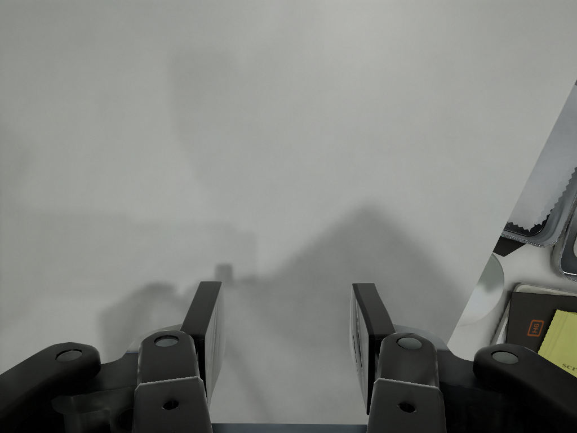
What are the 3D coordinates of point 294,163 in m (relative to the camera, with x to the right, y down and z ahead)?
(0.002, -0.021, 0.203)

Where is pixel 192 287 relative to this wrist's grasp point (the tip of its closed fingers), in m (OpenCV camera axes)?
(-0.040, 0.000, 0.058)

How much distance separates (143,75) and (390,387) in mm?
156

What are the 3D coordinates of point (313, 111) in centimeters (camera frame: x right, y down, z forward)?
(1.0, -4.1, 19.8)

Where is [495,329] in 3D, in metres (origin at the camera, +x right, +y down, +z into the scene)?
(0.149, 0.081, 0.370)

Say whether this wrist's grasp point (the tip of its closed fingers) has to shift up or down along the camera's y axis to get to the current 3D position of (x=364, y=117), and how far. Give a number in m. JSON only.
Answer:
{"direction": "up", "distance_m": 0.068}

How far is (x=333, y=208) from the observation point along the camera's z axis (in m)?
0.207

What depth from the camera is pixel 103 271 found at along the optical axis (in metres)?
0.218

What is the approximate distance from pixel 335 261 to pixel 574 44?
0.120 metres

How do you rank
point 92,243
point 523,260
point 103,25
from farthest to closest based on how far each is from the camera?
point 523,260
point 92,243
point 103,25

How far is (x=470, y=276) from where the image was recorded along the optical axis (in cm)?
21.1

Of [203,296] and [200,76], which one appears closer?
[203,296]

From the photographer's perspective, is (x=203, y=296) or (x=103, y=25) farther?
(x=103, y=25)

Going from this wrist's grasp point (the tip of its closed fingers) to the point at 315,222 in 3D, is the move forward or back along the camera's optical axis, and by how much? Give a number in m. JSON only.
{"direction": "forward", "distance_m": 0.049}

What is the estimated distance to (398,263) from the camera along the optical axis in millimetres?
211

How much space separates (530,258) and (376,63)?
0.229 metres

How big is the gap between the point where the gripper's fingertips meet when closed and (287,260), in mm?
54

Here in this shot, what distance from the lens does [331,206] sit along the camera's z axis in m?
0.207

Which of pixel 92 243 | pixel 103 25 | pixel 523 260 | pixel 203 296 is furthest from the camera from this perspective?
pixel 523 260

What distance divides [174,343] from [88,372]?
18 millimetres

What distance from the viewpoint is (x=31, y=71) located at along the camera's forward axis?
20.0 centimetres

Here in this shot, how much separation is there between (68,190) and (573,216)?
0.303 m

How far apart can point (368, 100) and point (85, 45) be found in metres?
0.110

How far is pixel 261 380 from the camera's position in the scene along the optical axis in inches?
8.92

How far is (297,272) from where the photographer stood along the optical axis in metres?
0.214

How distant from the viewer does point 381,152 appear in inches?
7.90

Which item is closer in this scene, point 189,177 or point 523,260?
point 189,177
